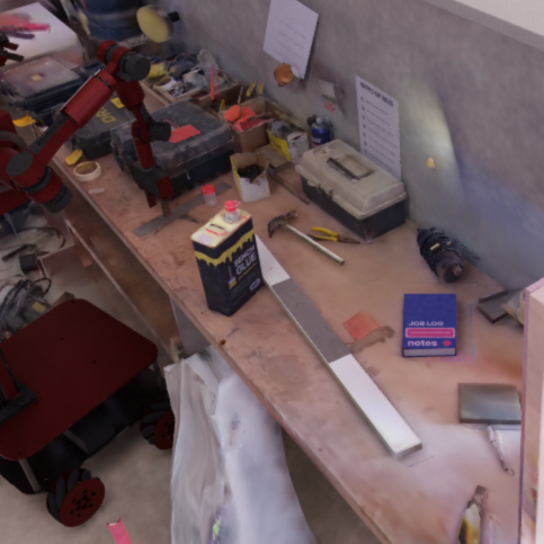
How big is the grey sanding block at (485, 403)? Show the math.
Actual size ≈ 14.1 cm
Edges: (458, 403), (519, 403)
Size in the image = 519 − 458 = 61 px
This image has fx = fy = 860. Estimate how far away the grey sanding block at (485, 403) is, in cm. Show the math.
Depth = focal length × actual size / size in the image = 860 × 14.1 / 61 = 198.8 cm
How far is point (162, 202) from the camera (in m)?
2.664
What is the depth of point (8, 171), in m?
2.166
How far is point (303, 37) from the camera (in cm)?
271.8
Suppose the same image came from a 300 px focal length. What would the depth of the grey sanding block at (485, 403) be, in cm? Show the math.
Depth = focal length × actual size / size in the image = 300 × 14.1 / 61 = 69.3 cm
